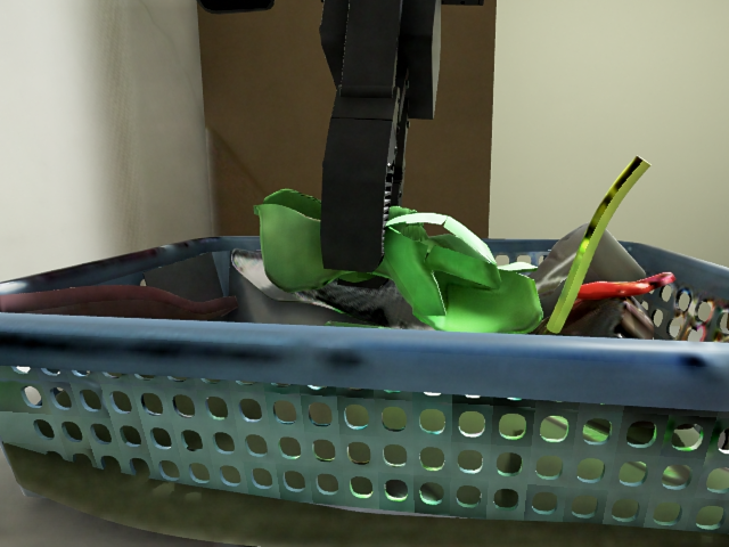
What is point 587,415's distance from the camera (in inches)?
4.87

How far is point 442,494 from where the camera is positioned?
0.148 m

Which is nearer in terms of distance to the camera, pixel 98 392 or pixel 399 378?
pixel 399 378

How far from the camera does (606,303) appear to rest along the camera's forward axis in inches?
8.11

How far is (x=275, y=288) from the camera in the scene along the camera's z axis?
322mm

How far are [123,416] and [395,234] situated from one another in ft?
0.400

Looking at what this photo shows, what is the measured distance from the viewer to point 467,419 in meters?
0.170

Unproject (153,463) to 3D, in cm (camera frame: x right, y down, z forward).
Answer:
(-6.7, 6.0, 15.7)

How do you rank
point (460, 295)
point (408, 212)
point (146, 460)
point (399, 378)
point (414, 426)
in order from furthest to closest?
point (408, 212) > point (460, 295) > point (146, 460) > point (414, 426) > point (399, 378)

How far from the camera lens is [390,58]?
0.703ft

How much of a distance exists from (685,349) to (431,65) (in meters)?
0.182

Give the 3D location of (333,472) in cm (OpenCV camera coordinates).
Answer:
(-0.9, 5.8, 14.5)

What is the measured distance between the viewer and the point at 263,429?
0.143 m

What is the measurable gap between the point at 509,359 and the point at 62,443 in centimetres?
14.4

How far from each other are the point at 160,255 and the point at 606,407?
0.244 metres

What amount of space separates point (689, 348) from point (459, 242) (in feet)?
0.493

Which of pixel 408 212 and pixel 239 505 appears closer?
pixel 239 505

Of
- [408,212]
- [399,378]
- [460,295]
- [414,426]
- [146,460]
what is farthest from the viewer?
[408,212]

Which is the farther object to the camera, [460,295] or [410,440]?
[460,295]

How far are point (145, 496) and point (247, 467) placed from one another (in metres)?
0.036

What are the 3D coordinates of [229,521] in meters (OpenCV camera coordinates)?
(-0.042, 0.076, 0.153)

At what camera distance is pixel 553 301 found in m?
0.233

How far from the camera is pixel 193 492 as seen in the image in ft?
0.511
